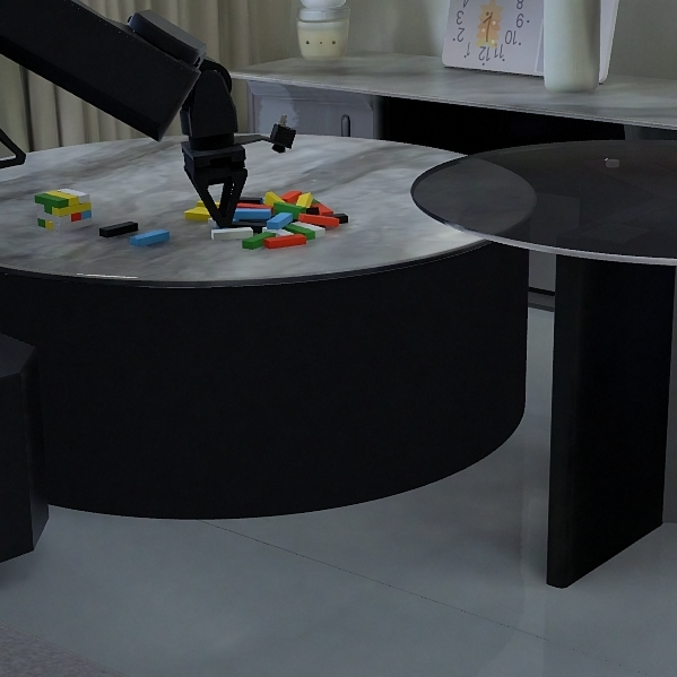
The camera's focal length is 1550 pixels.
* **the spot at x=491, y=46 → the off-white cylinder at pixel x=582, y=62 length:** 0.31 m
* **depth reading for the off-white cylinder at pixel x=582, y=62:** 2.71 m
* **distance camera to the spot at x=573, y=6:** 2.68 m
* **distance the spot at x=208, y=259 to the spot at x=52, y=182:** 0.51 m
